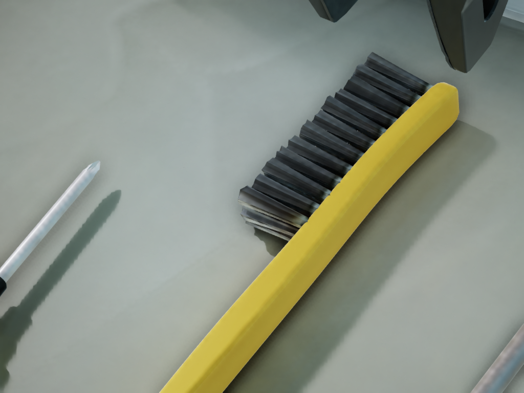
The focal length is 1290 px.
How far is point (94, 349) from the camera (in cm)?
37.1
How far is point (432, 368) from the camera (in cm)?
35.2
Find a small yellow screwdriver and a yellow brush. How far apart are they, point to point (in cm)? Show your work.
Small yellow screwdriver: at (87, 175), depth ≈ 39.8 cm
Yellow brush: at (320, 179), depth ≈ 37.7 cm
Offset in the image plane ≈ 7.1 cm
Depth offset = 39.8 - 37.7 = 2.1 cm
Total distance = √(offset in the image plane² + depth offset²) = √(7.1² + 2.1²) = 7.4 cm
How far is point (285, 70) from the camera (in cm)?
42.8
